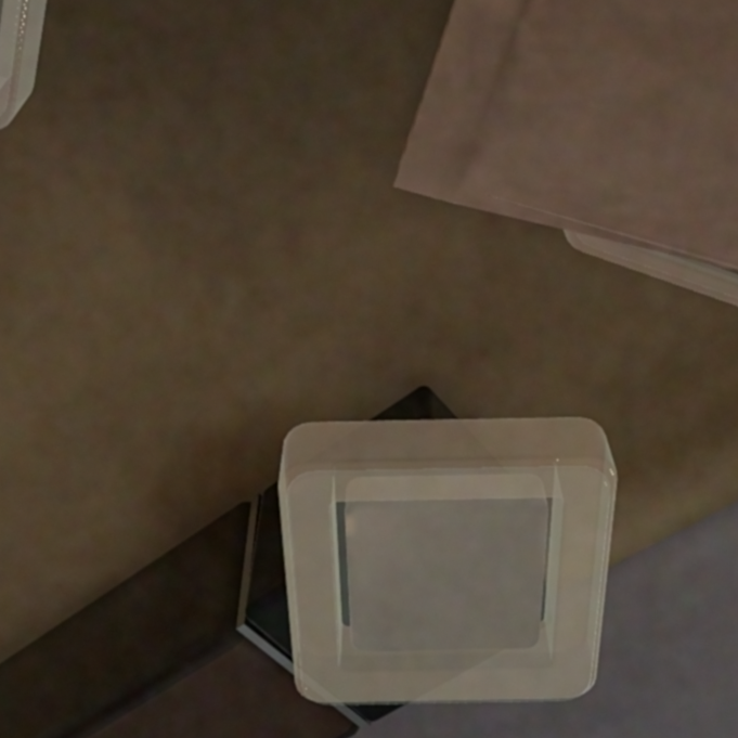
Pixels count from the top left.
Q1. Tell which is farther away: the spot at pixel column 559, row 288 or the small translucent square compact near column 442, row 512.
A1. spot at pixel column 559, row 288

Q2. nearer the camera? the spot at pixel column 201, row 163 or the spot at pixel column 496, row 206
A2. spot at pixel column 496, row 206

Q3. Estimate the camera's range to the spot at pixel column 431, row 250. Measure in cm.
A3. 16.6

Q4. If you stretched a string from the spot at pixel column 457, row 223 straight to the small translucent square compact near column 442, row 512, how long would it be (cm)?
A4. 4.6

